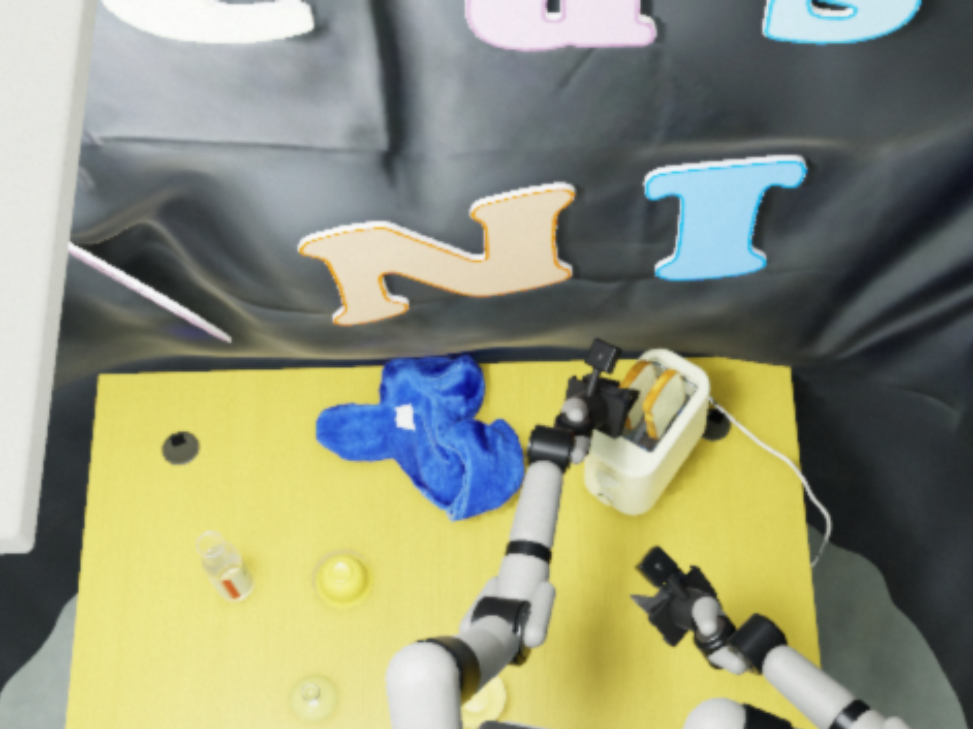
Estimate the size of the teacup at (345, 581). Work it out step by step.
Physical size ≈ 9.0 cm
Edge pixels: (316, 581), (373, 581)
Size in pixels = 373 - 316 = 57 px
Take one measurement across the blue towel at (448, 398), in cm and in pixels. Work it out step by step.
Physical size ≈ 21.6 cm
Edge pixels: (407, 472), (471, 359)
Size in pixels = √((471 - 407)² + (472 - 359)²) = 130 px
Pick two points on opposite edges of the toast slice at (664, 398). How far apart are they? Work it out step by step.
Physical size ≈ 9.7 cm
Edge pixels: (646, 426), (680, 375)
Size in pixels = √((680 - 646)² + (426 - 375)²) = 61 px
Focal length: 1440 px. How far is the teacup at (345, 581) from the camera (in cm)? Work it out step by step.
Distance from the camera = focal length · physical size / size in pixels = 1440 · 9.0 / 57 = 227.4 cm
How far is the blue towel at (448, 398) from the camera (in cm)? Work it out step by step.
Distance from the camera = focal length · physical size / size in pixels = 1440 · 21.6 / 130 = 239.3 cm
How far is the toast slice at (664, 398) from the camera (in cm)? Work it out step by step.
Distance from the camera = focal length · physical size / size in pixels = 1440 · 9.7 / 61 = 229.0 cm
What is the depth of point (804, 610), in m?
2.31
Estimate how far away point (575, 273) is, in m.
2.15
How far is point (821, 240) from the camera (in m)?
2.10
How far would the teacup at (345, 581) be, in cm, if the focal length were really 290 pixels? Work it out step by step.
Distance from the camera = focal length · physical size / size in pixels = 290 · 9.0 / 57 = 45.8 cm
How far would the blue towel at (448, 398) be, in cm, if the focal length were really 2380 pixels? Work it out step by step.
Distance from the camera = focal length · physical size / size in pixels = 2380 · 21.6 / 130 = 395.4 cm
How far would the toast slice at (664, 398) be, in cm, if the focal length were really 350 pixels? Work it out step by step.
Distance from the camera = focal length · physical size / size in pixels = 350 · 9.7 / 61 = 55.7 cm
